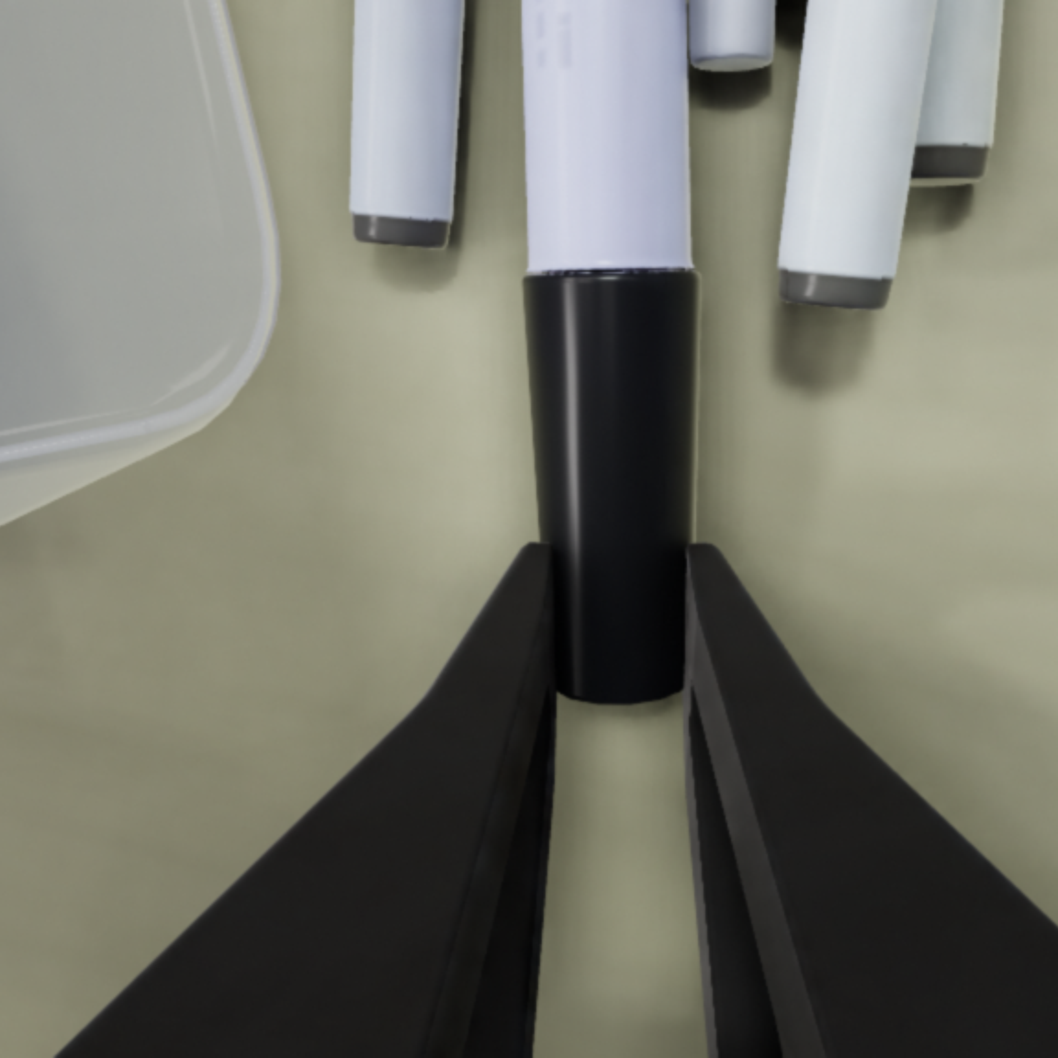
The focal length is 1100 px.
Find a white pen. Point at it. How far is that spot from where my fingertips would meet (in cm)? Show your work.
Where the fingertips would meet: at (619, 583), depth ~ 12.0 cm
White pen: at (871, 83), depth ~ 9.2 cm
Ahead = object depth - fingertip depth = 9.2 - 12.0 = -2.8 cm
Right of the fingertips ~ 2.1 cm
Down from the fingertips ~ -4.3 cm
Distance = sqrt(ahead**2 + right**2 + down**2) = sqrt((-2.8)**2 + 2.1**2 + (-4.3)**2) = 5.5 cm
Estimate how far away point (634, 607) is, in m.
0.112
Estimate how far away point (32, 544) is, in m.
0.144
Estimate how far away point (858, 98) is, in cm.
9.2
